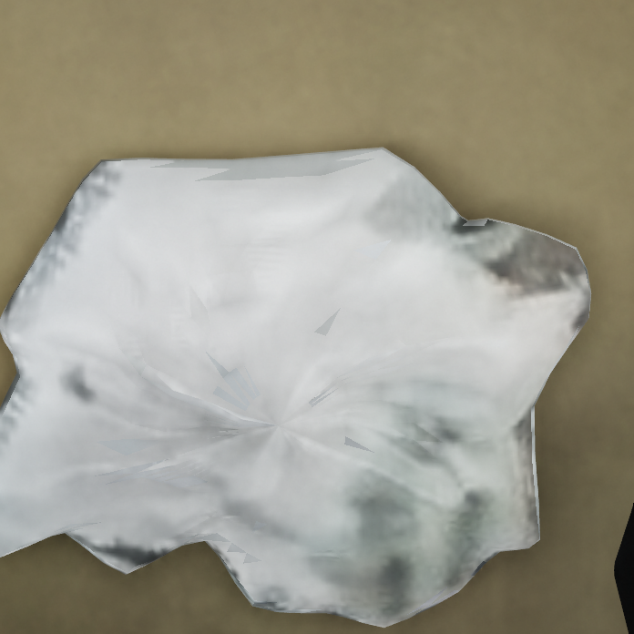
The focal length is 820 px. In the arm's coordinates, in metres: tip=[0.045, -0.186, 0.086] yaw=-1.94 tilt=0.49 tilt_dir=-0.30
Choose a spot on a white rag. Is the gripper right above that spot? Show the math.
White rag: pixel (298, 306)
Spot straight below the gripper: (262, 469)
Error right in the picture ≈ 0.005 m
Error up in the picture ≈ 0.028 m
Picture right, in the arm's axes = (cos(yaw), sin(yaw)) = (cos(-1.94), sin(-1.94)) = (-0.361, -0.933)
Picture up, in the arm's axes = (-sin(yaw), cos(yaw)) = (0.933, -0.361)
Move = error right × picture right + error up × picture up = 0.005 × (-0.361, -0.933) + 0.028 × (0.933, -0.361) = (0.024, -0.015) m
New position = tip + move = (0.045, -0.186) + (0.024, -0.015) = (0.069, -0.201) m
Distance to move = √(0.024² + (-0.015)²) = 0.028 m
Lined up (within 0.02 m)? 0.028 ≥ 0.02, so no
